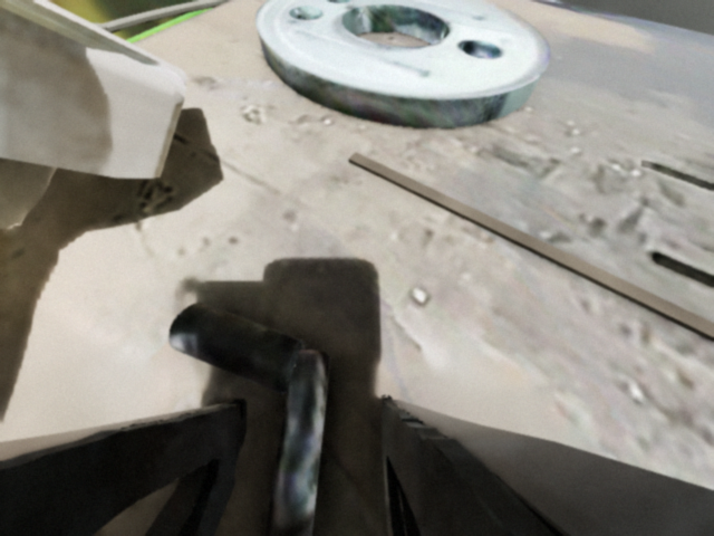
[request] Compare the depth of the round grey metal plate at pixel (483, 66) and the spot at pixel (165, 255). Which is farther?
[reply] the round grey metal plate at pixel (483, 66)
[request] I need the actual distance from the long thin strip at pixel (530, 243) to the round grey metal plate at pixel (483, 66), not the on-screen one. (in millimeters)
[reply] 113 mm
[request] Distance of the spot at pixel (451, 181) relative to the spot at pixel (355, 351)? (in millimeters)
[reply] 93 mm
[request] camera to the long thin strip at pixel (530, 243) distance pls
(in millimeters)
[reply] 107 mm
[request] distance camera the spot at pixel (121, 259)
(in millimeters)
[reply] 105 mm
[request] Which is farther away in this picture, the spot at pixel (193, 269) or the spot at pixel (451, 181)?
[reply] the spot at pixel (451, 181)
